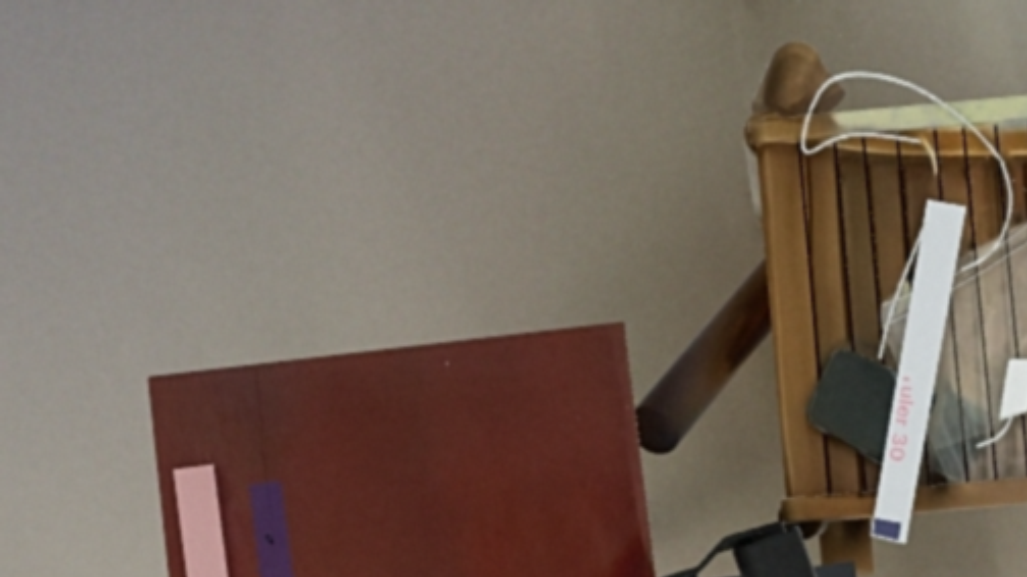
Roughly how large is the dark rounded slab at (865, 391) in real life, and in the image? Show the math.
Actual size ≈ 8.5 cm
Edge pixels: (841, 441), (880, 364)
Size in pixels = √((880 − 841)² + (441 − 364)²) = 86 px
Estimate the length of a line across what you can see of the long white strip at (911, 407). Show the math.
Actual size ≈ 33.8 cm
Edge pixels: (889, 539), (946, 204)
Size in pixels = √((946 − 889)² + (539 − 204)²) = 340 px
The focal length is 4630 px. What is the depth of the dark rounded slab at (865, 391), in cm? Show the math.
Depth = focal length × actual size / size in pixels = 4630 × 8.5 / 86 = 457.6 cm
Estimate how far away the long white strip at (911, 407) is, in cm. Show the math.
Depth = focal length × actual size / size in pixels = 4630 × 33.8 / 340 = 460.3 cm
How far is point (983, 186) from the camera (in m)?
4.470
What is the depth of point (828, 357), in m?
4.446
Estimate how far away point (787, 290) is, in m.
4.458
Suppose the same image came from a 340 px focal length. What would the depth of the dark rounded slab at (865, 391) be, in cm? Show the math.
Depth = focal length × actual size / size in pixels = 340 × 8.5 / 86 = 33.6 cm
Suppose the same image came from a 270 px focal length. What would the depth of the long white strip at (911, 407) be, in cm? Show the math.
Depth = focal length × actual size / size in pixels = 270 × 33.8 / 340 = 26.8 cm
